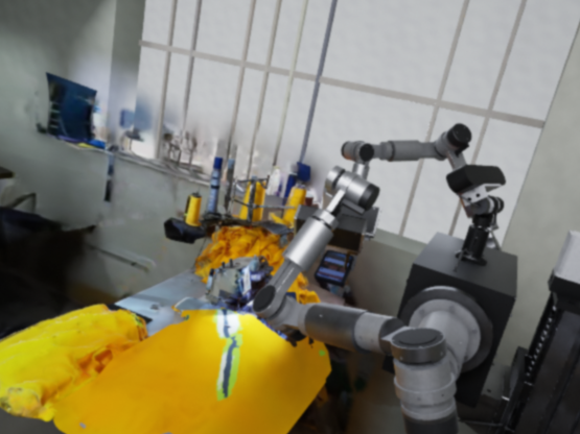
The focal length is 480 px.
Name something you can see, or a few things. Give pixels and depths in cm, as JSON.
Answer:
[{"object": "yellow thread cone", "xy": [193, 205], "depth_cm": 159.9}, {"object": "yellow garment", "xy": [264, 381], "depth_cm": 126.9}, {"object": "thread stand", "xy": [225, 218], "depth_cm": 177.4}]

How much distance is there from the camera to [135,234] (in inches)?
100.58

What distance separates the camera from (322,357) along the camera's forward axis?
154.4 cm

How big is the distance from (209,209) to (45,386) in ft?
2.72

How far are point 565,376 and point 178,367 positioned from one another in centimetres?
87.8

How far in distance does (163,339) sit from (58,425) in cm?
33.8

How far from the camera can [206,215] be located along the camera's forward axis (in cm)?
174.1

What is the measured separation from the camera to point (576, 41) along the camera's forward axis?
5.128 ft

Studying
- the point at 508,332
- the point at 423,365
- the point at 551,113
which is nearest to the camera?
the point at 423,365

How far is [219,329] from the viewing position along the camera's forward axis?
1341 millimetres

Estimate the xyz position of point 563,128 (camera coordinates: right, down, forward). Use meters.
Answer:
(0.927, -0.298, 1.619)

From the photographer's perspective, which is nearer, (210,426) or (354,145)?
(210,426)

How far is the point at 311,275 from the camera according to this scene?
213.2cm

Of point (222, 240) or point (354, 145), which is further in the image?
point (222, 240)

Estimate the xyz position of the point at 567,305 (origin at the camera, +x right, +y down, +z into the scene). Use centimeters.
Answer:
(48.8, 15.5, 83.7)

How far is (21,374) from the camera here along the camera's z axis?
3.633 ft

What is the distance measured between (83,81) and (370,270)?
5.898 feet

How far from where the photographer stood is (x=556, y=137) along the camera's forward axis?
163.3 centimetres
